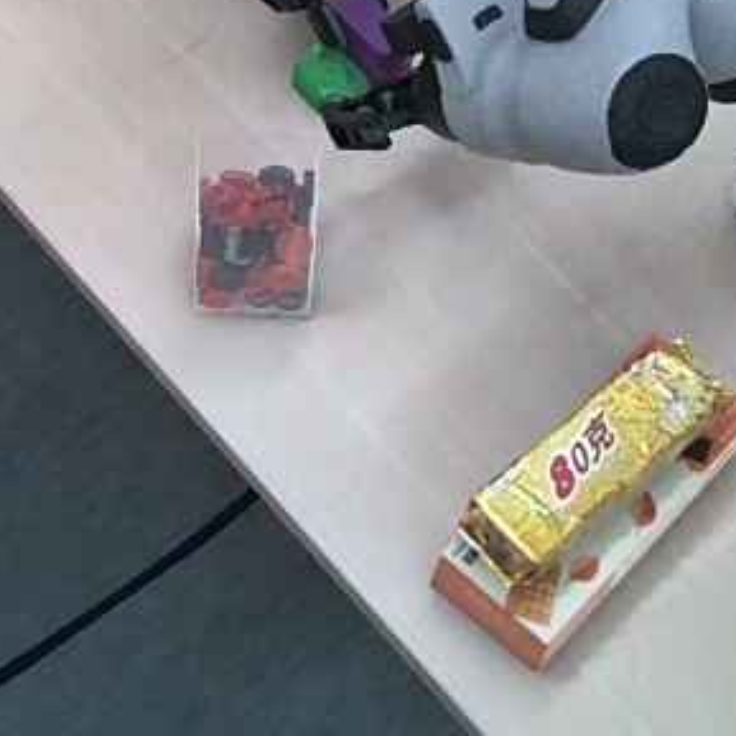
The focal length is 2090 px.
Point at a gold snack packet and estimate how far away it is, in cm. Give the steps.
Location: (546, 497)
Edges: (481, 557), (705, 369)
Span in pixels = sqrt((705 - 481)^2 + (557 - 369)^2) = 292 px
Actual span ≈ 19.2 cm
Distance = focal length * actual span / span in pixels = 2090 * 19.2 / 292 = 137.4 cm
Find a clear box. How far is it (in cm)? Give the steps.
Location: (235, 273)
Edges: (196, 222), (315, 222)
Span in pixels = 315 - 196 = 119 px
Actual span ≈ 7.9 cm
Distance = focal length * actual span / span in pixels = 2090 * 7.9 / 119 = 138.7 cm
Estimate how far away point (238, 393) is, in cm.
144.8
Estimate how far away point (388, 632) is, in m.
1.364
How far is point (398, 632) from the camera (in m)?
1.353
